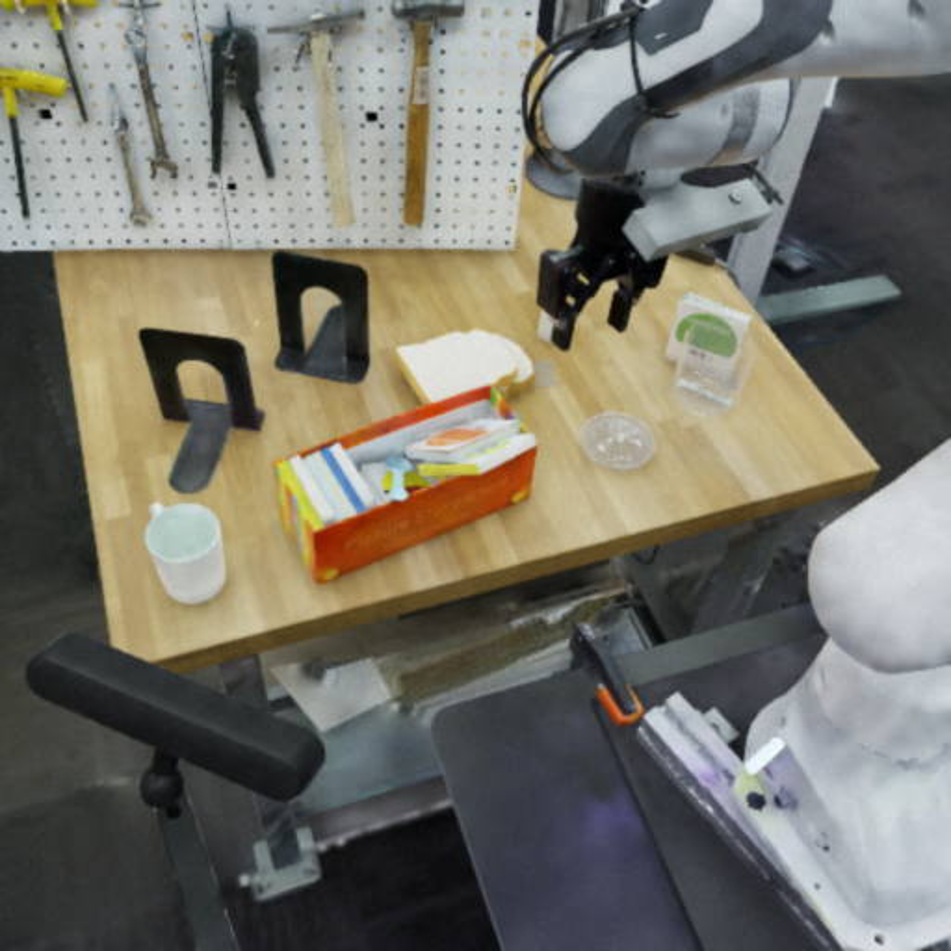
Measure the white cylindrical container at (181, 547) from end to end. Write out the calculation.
Physical size ≈ 10.4 cm
Edges: (184, 503), (184, 603)
Size in pixels = 603 - 503 = 100 px
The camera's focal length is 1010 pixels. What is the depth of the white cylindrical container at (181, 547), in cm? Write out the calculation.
Depth = focal length × physical size / size in pixels = 1010 × 10.4 / 100 = 105.0 cm
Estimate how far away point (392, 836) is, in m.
1.651
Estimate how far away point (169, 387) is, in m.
1.170
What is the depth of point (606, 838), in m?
0.890
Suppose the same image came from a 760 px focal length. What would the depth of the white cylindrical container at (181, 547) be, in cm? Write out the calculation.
Depth = focal length × physical size / size in pixels = 760 × 10.4 / 100 = 79.0 cm
